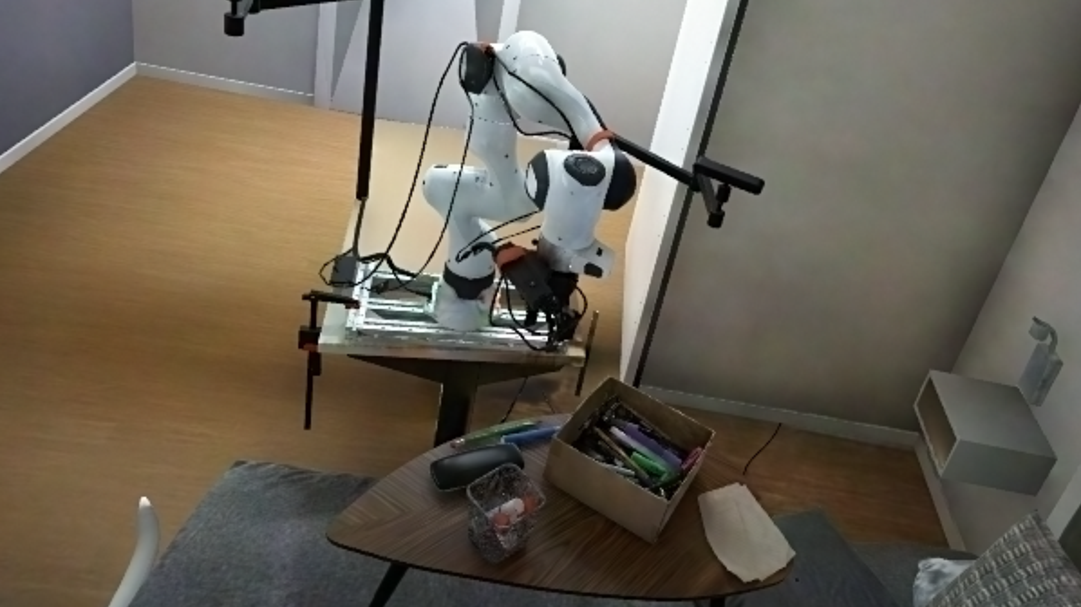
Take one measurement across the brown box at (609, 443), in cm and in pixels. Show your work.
True size ≈ 24.2 cm
Opposite edges: (567, 418), (686, 490)
Apparent size = √((686 − 567)² + (490 − 418)²) = 139 px
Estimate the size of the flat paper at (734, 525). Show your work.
True size ≈ 18.2 cm
Opposite edges: (709, 491), (771, 574)
Apparent size = √((771 − 709)² + (574 − 491)²) = 104 px
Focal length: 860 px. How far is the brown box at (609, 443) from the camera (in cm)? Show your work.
Depth = focal length × true size / apparent size = 860 × 24.2 / 139 = 149.7 cm
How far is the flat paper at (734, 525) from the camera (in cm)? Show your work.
Depth = focal length × true size / apparent size = 860 × 18.2 / 104 = 150.5 cm
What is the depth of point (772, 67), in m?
2.61
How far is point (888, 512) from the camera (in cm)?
295.4
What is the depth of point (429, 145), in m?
2.87
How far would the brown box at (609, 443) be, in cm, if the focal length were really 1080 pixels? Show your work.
Depth = focal length × true size / apparent size = 1080 × 24.2 / 139 = 188.0 cm
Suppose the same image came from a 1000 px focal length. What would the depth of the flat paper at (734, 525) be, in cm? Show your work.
Depth = focal length × true size / apparent size = 1000 × 18.2 / 104 = 175.0 cm
